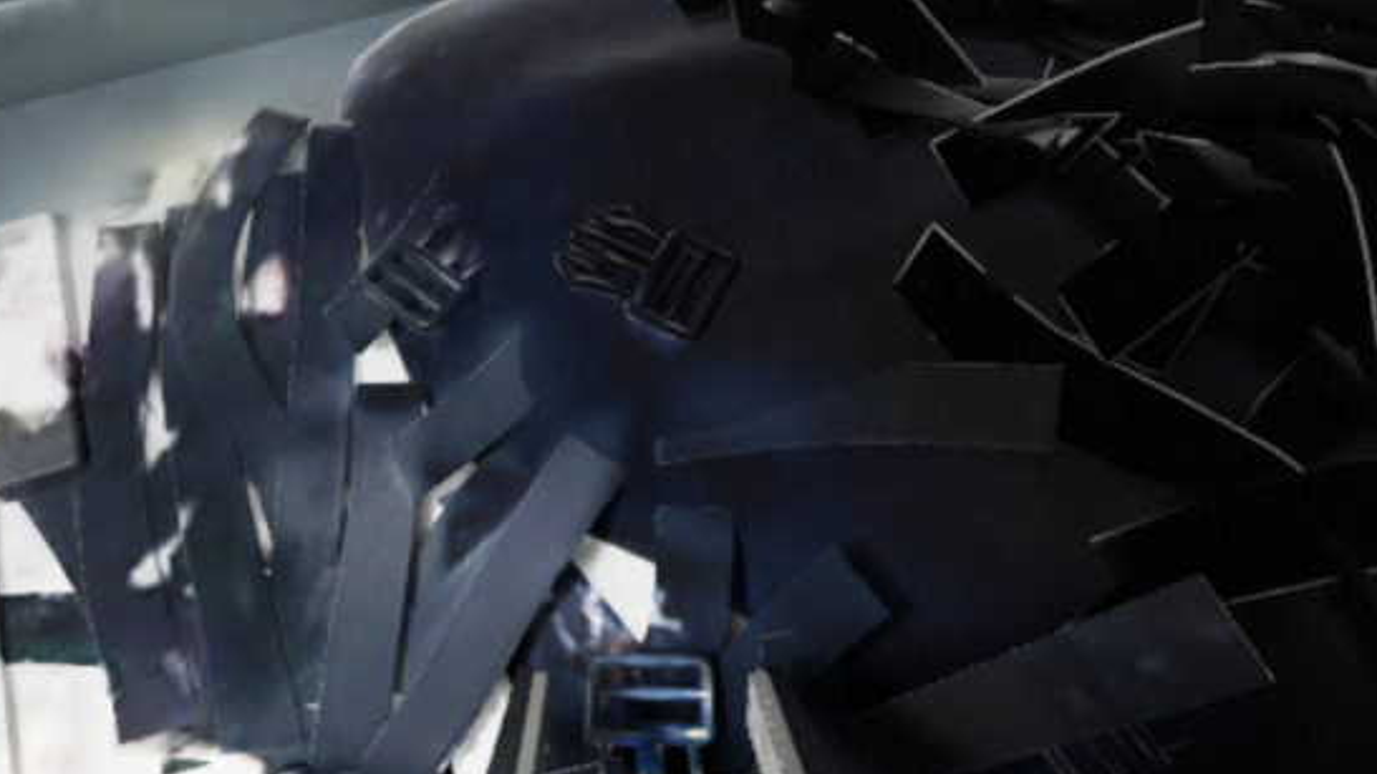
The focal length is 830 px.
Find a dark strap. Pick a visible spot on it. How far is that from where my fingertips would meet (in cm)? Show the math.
Where the fingertips would meet: at (650, 695), depth ≈ 17.7 cm
Dark strap: at (1095, 669), depth ≈ 15.4 cm
Forward = object depth − fingertip depth = 15.4 − 17.7 = -2.3 cm
Right of the fingertips ≈ 8.2 cm
Down from the fingertips ≈ -1.1 cm
Total distance = √(forward² + right² + down²) = √((-2.3)² + 8.2² + (-1.1)²) = 8.6 cm
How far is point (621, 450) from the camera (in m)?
0.213
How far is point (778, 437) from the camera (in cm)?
18.9
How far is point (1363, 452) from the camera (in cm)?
15.7
